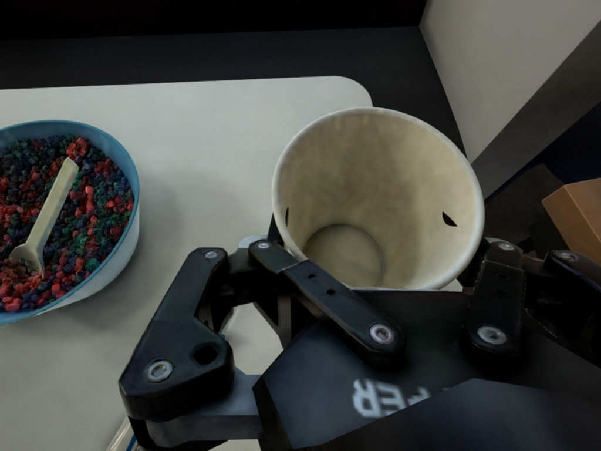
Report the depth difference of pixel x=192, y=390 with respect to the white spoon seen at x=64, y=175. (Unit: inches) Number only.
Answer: -5.2
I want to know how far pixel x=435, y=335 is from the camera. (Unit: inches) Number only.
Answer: 3.2
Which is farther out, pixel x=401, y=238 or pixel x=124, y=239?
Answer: pixel x=124, y=239
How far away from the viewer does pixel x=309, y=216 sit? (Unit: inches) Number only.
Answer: 8.1
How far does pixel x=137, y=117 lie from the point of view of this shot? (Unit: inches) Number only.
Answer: 14.4
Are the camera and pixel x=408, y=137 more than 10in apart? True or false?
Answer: False.
